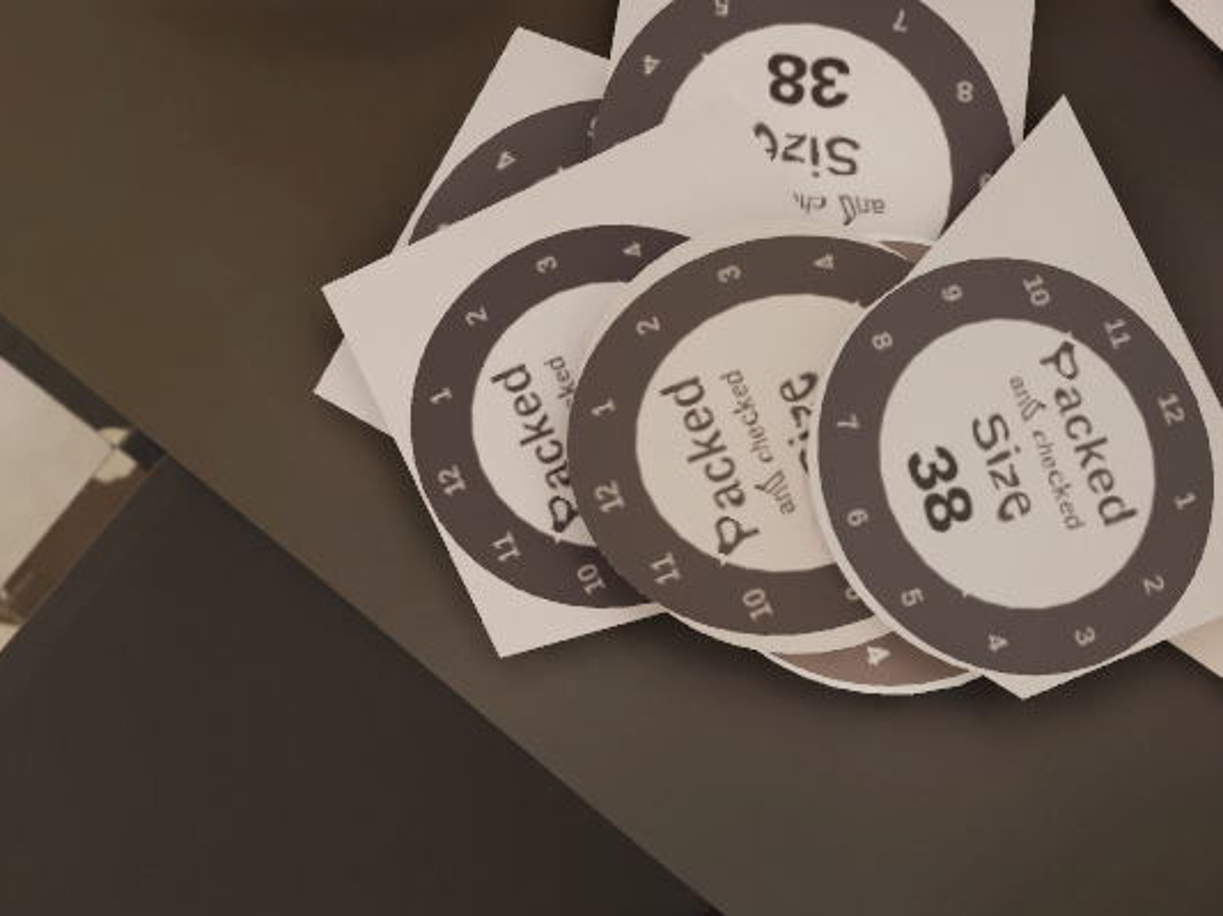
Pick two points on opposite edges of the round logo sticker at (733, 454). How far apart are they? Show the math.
Actual span ≈ 4.9 cm
Endpoints: (722, 640), (749, 222)
Apparent span = sqrt((749 - 722)^2 + (640 - 222)^2) = 419 px
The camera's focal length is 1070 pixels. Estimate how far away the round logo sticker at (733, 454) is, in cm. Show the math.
Distance = focal length * actual span / apparent span = 1070 * 4.9 / 419 = 12.5 cm
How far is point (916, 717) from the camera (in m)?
0.126
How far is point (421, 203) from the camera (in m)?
0.135
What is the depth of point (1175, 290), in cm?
13.4
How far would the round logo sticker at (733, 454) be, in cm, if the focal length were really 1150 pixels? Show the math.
Distance = focal length * actual span / apparent span = 1150 * 4.9 / 419 = 13.4 cm
